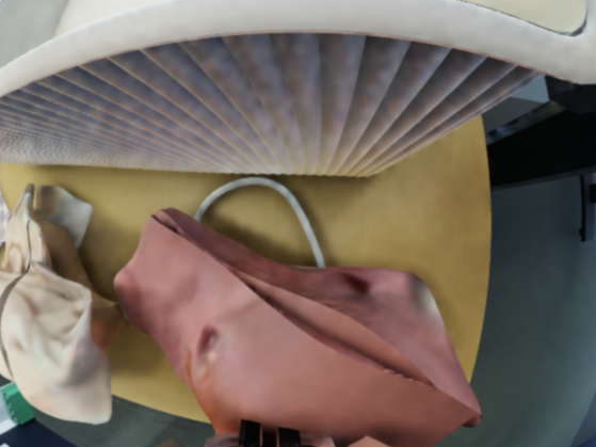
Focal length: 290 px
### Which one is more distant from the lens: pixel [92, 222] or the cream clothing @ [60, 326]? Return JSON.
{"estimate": "pixel [92, 222]"}

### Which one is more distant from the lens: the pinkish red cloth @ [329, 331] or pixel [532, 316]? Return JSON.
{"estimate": "pixel [532, 316]"}

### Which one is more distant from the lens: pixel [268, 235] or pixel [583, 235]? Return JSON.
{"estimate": "pixel [583, 235]"}

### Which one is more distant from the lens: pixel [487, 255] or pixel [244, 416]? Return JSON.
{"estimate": "pixel [487, 255]"}

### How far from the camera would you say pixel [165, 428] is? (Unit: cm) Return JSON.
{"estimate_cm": 104.8}

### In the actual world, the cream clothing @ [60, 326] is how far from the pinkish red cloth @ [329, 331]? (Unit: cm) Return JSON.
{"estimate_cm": 12.4}

